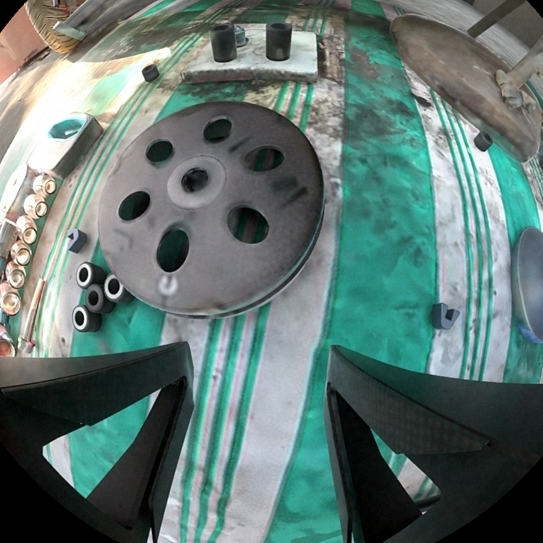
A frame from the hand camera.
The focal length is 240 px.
Give the along-axis distance from the fingertip plane to the grey slider near (448, 317). Reply in plain English.
Answer: 51 mm forward.
What is the two-direction offset between the gripper axis and the flat whitish slab near (203, 66)? Reply in plain English.
Answer: 67 mm to the left and 196 mm up to line up with the flat whitish slab near (203, 66).
Along the gripper's forward direction, how far do the fingertips have left to the flat whitish slab near (203, 66)? Reply in plain English.
Answer: About 140 mm along the axis.
